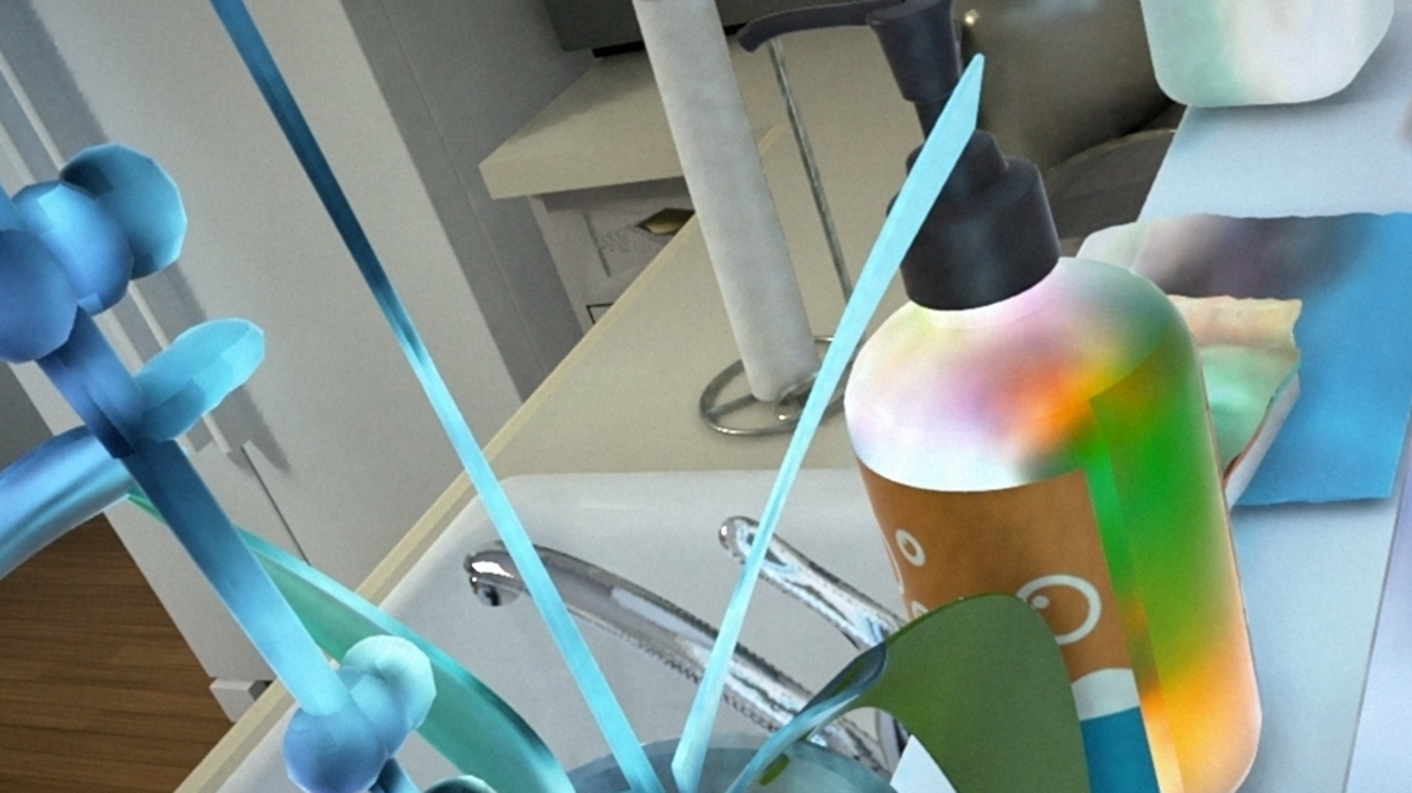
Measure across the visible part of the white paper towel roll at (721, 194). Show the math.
Physical span ≈ 5.0 cm
Edges: (693, 203), (767, 181)
Apparent span = √((767 - 693)² + (203 - 181)²) = 77 px
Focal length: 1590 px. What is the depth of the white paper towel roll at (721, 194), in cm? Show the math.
Distance = focal length × physical span / apparent span = 1590 × 5.0 / 77 = 103.2 cm
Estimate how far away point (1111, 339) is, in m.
0.279
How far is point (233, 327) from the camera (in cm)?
14.4
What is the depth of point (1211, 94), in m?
0.616
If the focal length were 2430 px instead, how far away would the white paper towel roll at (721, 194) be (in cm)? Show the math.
Distance = focal length × physical span / apparent span = 2430 × 5.0 / 77 = 157.8 cm
